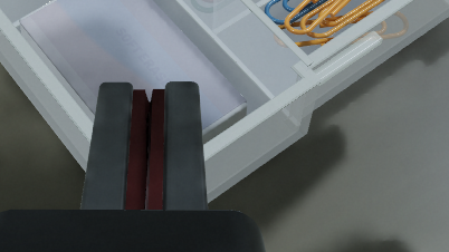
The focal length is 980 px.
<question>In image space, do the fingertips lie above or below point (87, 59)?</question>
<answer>below</answer>
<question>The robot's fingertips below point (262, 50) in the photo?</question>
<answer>yes</answer>
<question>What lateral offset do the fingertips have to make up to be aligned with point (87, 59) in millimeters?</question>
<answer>16 mm to the left</answer>
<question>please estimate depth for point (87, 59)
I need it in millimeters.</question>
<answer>about 220 mm</answer>
